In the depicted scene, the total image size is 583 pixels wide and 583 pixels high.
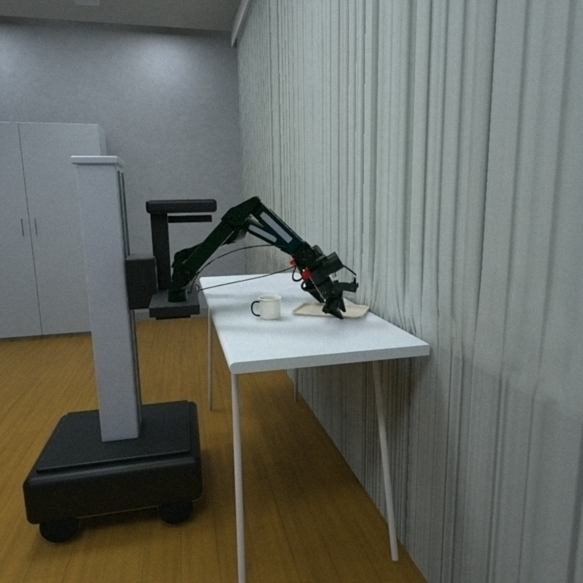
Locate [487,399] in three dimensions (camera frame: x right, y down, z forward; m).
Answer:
(0.448, 0.247, 1.084)

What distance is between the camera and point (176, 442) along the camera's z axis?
173.3 cm

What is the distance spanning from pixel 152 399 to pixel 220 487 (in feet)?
3.410

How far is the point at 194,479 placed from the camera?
1660 millimetres

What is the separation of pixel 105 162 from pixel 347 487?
1516 mm

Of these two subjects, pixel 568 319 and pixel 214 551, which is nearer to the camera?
pixel 568 319

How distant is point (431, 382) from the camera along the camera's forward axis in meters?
1.328

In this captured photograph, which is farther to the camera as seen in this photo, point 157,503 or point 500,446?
point 157,503

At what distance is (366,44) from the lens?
1.617 m

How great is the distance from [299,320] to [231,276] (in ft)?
3.523

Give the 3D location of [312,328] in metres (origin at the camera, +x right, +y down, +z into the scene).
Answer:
(0.067, 0.117, 1.491)

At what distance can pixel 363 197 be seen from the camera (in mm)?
1722

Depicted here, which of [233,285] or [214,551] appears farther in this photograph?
[233,285]

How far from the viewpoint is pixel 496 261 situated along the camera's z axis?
40.27 inches

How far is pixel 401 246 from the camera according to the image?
57.34 inches

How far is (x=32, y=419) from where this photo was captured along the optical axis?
2.563 m

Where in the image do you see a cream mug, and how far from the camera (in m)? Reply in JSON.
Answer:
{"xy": [267, 313], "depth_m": 1.600}

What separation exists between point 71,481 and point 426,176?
1.469 m
